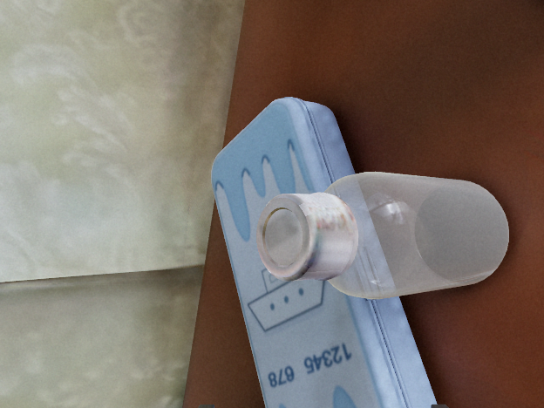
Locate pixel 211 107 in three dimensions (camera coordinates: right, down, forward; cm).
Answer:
(-4.6, -7.3, 40.3)

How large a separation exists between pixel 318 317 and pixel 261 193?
2.92 inches

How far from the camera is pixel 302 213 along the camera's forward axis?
0.512 feet

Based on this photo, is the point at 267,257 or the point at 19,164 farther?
the point at 19,164

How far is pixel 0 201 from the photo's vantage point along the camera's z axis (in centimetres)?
32.9

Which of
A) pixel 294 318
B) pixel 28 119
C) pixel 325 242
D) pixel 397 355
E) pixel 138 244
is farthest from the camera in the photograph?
pixel 138 244

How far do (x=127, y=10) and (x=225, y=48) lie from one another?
78 mm

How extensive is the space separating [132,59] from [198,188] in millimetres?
106

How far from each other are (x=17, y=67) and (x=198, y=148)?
0.13 meters

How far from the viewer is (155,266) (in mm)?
399

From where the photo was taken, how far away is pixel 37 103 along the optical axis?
0.33 meters

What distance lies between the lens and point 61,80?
336 mm

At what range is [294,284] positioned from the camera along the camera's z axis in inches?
10.39

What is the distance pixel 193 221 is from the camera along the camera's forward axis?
413 millimetres

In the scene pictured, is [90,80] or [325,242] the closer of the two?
[325,242]

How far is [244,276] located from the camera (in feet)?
0.97

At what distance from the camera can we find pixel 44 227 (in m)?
0.35

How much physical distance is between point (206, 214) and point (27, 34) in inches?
6.88

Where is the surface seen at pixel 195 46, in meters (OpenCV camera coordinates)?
(-0.055, -0.114, 0.385)

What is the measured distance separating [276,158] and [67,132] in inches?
5.98

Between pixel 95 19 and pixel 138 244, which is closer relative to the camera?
pixel 95 19

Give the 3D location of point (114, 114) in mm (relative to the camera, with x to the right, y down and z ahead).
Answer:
(-106, -60, 361)

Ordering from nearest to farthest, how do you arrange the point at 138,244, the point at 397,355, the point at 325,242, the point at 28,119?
1. the point at 325,242
2. the point at 397,355
3. the point at 28,119
4. the point at 138,244
